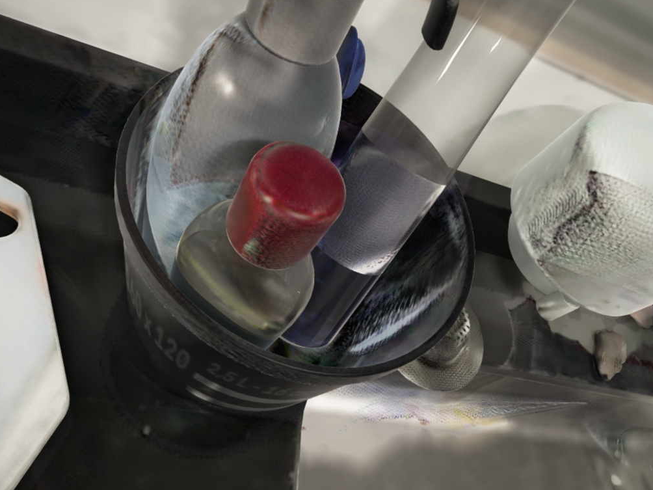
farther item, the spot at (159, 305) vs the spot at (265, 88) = spot at (159, 305)
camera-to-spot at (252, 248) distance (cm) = 14
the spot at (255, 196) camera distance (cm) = 12
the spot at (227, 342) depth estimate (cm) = 16
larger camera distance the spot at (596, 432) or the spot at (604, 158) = spot at (596, 432)
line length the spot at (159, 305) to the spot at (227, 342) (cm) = 4
